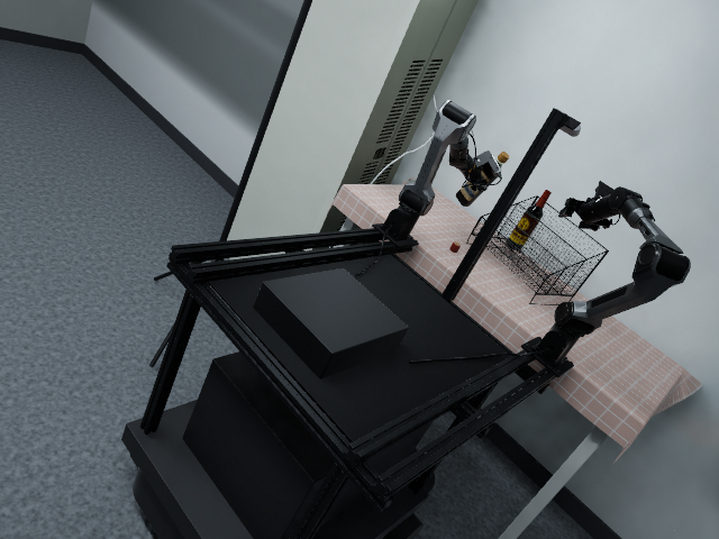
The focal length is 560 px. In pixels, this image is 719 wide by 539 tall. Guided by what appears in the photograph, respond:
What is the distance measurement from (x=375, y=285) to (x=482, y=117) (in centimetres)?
108.7

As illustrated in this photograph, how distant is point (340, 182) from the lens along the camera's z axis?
218.9 cm

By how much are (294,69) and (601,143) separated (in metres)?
1.22

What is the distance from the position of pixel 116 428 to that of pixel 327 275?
0.88 meters

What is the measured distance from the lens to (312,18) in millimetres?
2179

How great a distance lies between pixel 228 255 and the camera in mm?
1318

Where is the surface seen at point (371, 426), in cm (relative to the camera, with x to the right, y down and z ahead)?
(2.2, 29.2, 103.8)

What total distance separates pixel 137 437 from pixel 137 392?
46.7 cm

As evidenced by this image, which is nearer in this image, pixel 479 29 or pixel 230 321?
pixel 230 321

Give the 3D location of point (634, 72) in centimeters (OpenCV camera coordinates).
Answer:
(92.6, -66.5, 188.1)

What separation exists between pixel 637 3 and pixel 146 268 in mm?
2094

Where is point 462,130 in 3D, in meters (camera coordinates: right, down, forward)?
(0.282, -0.381, 1.533)

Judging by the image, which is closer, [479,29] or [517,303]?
[517,303]

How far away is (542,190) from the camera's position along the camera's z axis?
2123 millimetres

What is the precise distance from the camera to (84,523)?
1403 mm

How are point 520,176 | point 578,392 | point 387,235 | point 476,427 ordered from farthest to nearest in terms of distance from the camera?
point 387,235 → point 578,392 → point 520,176 → point 476,427

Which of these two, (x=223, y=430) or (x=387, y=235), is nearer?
(x=223, y=430)

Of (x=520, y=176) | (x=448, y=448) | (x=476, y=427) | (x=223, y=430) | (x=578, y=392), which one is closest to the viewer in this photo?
(x=448, y=448)

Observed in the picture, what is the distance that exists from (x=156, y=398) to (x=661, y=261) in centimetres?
119.2

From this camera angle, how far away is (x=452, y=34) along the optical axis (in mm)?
2098

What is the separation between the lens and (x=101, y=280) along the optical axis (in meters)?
2.19

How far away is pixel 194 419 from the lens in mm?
1378

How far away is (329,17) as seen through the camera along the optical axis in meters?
2.12
